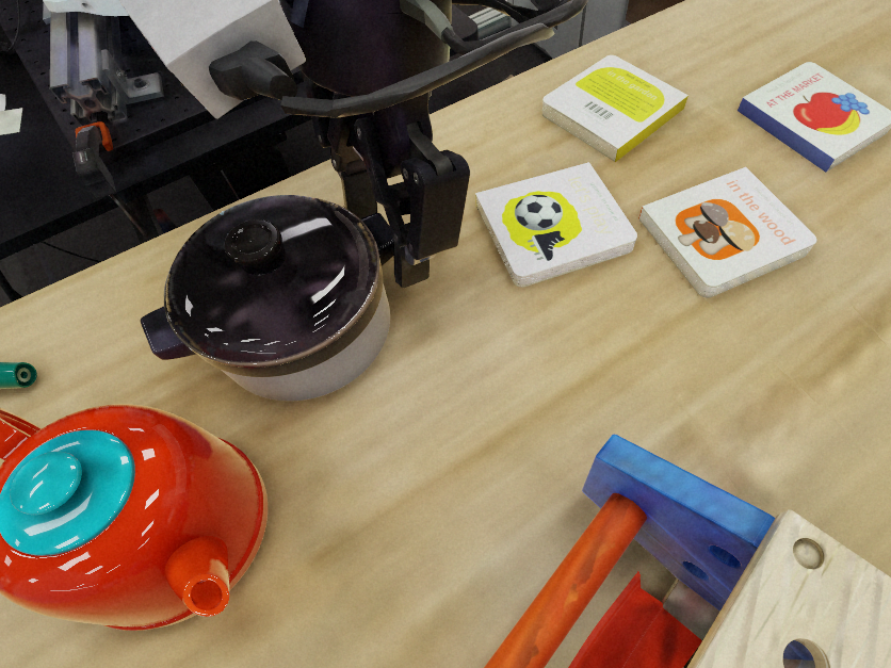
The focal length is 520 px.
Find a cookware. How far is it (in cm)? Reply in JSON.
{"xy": [264, 305], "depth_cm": 28.7}
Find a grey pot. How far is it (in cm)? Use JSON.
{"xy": [323, 365], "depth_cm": 31.1}
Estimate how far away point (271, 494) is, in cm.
31.3
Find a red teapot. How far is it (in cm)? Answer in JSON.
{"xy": [177, 548], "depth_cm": 23.6}
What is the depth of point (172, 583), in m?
0.22
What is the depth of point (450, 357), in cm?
35.6
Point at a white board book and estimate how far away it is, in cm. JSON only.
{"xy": [619, 110], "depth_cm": 45.2}
